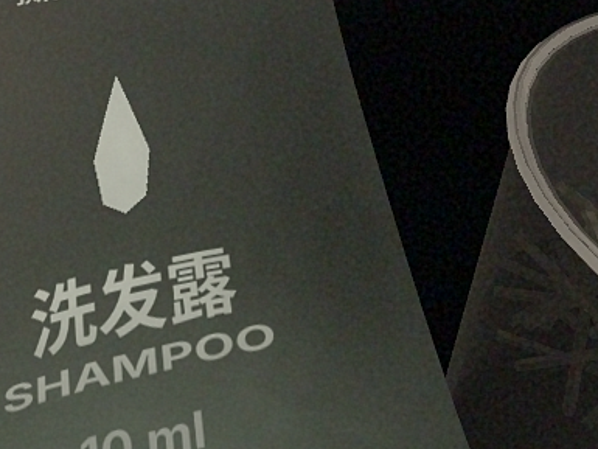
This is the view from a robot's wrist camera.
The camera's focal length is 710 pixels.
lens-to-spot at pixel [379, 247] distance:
8.2 cm
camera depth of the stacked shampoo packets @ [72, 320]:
7.7 cm
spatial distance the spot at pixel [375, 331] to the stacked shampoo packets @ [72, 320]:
3.3 cm
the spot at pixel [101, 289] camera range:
7.8 cm
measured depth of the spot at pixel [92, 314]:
7.7 cm
